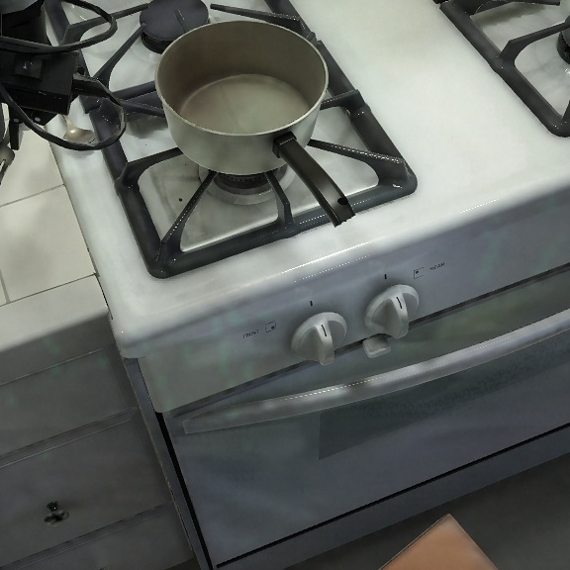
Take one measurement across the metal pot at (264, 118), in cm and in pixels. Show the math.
True size ≈ 12.9 cm
Opposite edges: (176, 144), (317, 116)
Size in the image = √((317 − 176)² + (144 − 116)²) = 144 px
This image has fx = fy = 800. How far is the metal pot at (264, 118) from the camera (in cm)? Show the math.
Depth = focal length × true size ÷ size in the image = 800 × 12.9 ÷ 144 = 71.7 cm
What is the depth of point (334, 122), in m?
0.816
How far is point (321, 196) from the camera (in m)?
0.624
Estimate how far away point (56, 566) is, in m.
1.144
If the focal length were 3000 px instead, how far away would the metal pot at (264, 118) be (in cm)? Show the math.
Depth = focal length × true size ÷ size in the image = 3000 × 12.9 ÷ 144 = 268.8 cm
